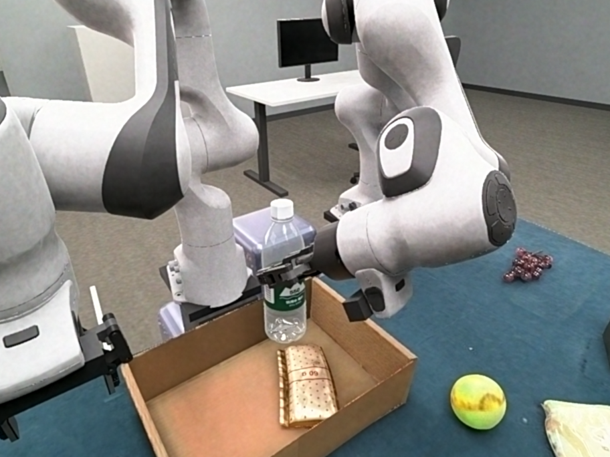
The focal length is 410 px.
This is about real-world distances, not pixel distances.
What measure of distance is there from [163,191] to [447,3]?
603 millimetres

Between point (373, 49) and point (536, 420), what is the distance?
0.61 m

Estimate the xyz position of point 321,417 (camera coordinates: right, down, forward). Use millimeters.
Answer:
(24, 285, 642)

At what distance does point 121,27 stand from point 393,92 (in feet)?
2.11

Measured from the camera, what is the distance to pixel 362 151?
1053 millimetres

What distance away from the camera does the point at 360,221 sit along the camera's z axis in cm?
46.0

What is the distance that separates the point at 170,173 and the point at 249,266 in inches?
31.18

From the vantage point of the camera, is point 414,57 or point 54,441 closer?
point 414,57

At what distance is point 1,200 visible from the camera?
0.25 m

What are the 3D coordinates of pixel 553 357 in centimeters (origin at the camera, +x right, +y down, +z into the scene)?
(44.9, 23.2, 77.0)

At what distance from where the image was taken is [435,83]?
0.56 metres

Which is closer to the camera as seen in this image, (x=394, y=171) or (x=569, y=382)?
(x=394, y=171)

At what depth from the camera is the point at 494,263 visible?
1029 millimetres

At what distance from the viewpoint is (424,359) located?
769mm

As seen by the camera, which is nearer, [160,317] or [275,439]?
[275,439]

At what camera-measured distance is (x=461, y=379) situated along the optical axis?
2.136 feet

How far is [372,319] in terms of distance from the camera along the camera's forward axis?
860 mm
